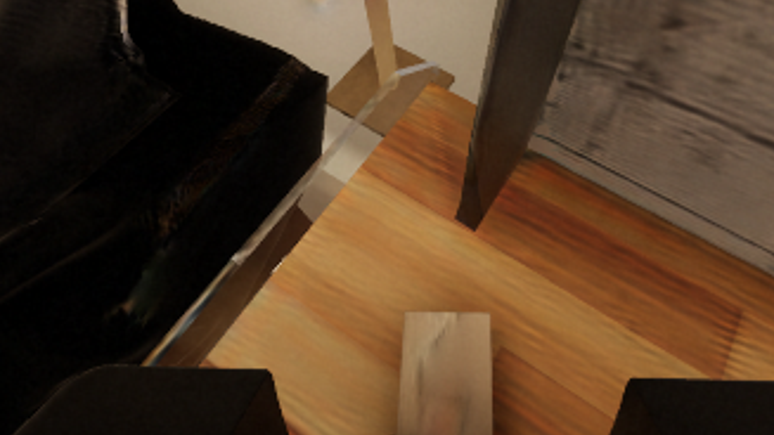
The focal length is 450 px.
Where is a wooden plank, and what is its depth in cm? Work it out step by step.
Location: (453, 398)
Edge pixels: (400, 394), (492, 394)
Apparent span = 492 - 400 = 92 px
Real span ~ 2.8 cm
Depth = focal length * real span / apparent span = 450 * 2.8 / 92 = 13.7 cm
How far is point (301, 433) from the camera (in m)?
0.15
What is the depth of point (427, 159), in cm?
20.4
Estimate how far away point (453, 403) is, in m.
0.14
